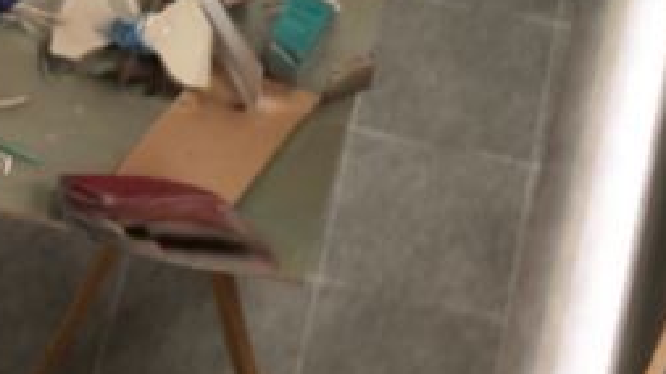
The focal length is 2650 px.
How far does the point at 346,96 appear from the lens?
4.69 metres

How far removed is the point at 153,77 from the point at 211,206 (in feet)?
0.99

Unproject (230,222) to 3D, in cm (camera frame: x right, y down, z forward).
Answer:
(-17.3, 6.0, 446.9)

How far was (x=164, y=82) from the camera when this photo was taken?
466.3cm

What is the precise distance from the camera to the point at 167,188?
4490 mm

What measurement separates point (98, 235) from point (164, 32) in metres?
0.41

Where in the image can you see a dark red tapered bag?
[209, 225]

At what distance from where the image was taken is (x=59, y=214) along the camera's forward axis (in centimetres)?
449.0

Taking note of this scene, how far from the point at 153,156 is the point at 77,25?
0.946ft

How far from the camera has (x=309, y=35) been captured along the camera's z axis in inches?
181.76

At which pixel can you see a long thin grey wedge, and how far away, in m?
[225,53], 4.664 m

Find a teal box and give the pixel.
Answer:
(296, 56)

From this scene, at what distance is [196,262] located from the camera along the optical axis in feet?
14.65

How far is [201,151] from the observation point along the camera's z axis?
458.8 cm

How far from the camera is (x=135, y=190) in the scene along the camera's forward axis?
14.717 ft

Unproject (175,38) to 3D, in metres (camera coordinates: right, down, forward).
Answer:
(-0.277, -0.261, 4.658)

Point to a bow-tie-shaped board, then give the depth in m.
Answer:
(82, 14), 4.681 m

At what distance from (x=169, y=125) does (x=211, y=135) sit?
0.249 ft
